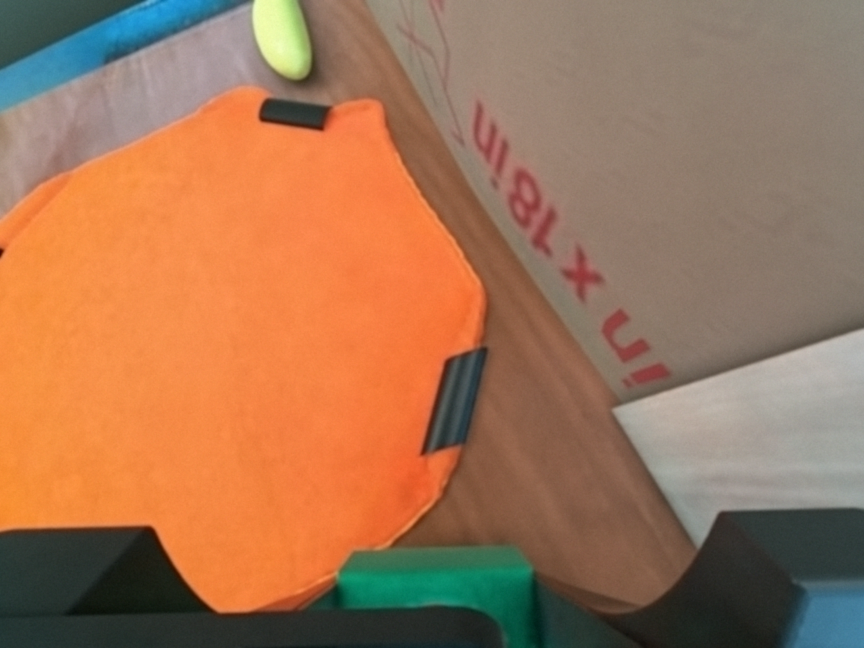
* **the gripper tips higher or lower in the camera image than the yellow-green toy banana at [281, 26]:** lower
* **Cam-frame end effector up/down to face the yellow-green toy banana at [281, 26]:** up
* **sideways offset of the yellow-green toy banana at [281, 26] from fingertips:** left by 0.09 metres
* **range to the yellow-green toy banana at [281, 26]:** 0.24 metres
